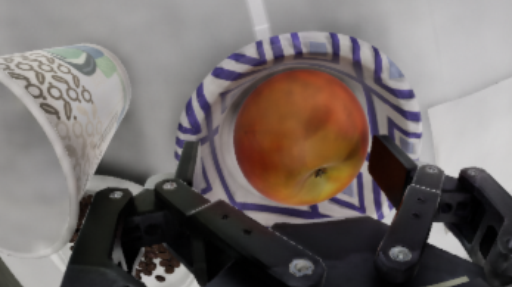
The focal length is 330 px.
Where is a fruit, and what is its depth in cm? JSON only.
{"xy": [301, 131], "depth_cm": 14.4}
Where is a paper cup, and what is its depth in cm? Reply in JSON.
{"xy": [2, 119], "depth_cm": 15.4}
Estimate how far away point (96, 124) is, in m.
0.134
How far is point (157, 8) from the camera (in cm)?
19.0
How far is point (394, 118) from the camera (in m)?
0.182
